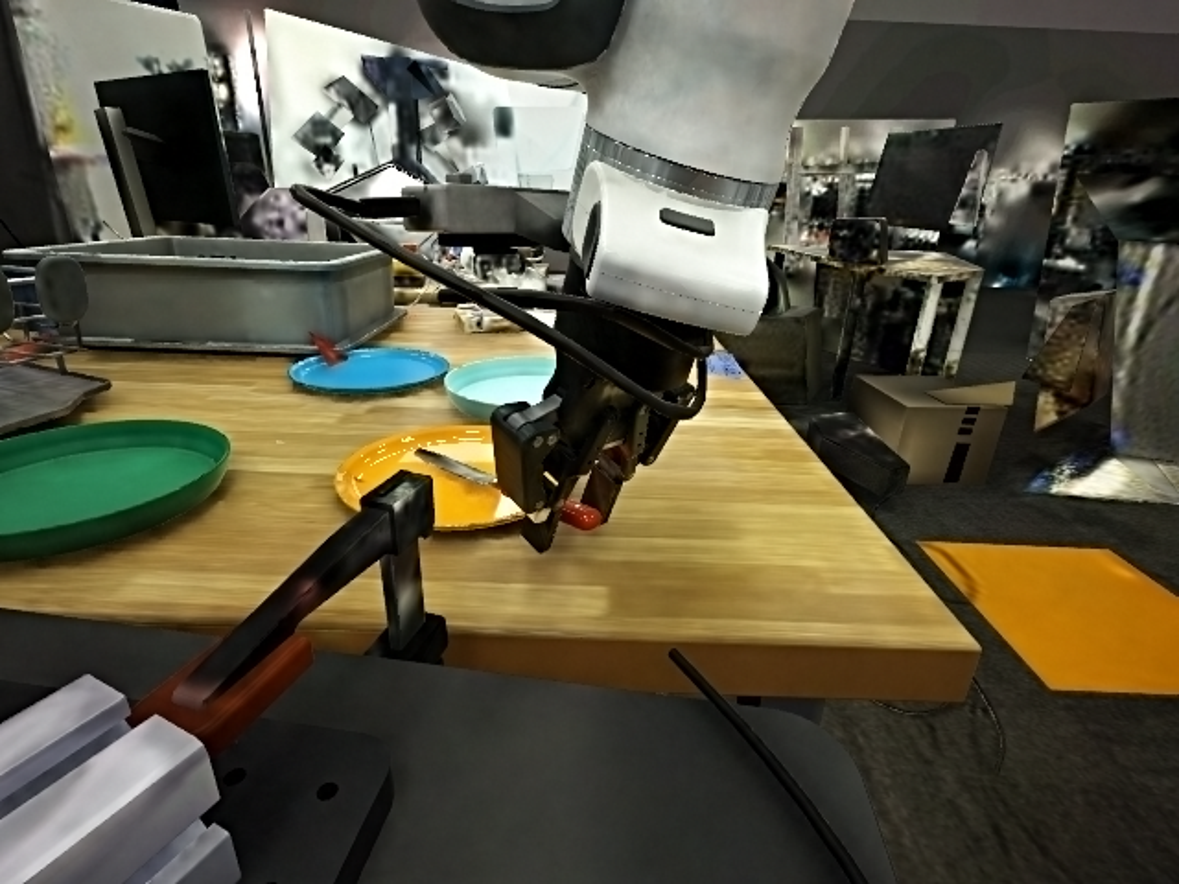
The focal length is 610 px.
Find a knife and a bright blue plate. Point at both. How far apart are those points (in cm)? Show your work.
Knife: pixel (444, 461), depth ≈ 47.5 cm
Bright blue plate: pixel (384, 365), depth ≈ 74.3 cm
Gap in the image plane ≈ 17.6 cm
Depth gap = 74.3 - 47.5 = 26.8 cm
Straight-line distance = √(gap in the image plane² + depth gap²) = √(17.6² + 26.8²) = 32.1 cm
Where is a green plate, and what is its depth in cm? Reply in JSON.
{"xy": [70, 483], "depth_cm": 43.1}
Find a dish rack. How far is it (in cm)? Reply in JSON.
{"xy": [45, 304], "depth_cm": 51.7}
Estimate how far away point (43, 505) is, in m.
0.401
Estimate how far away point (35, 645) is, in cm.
21.8
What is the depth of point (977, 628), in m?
1.446
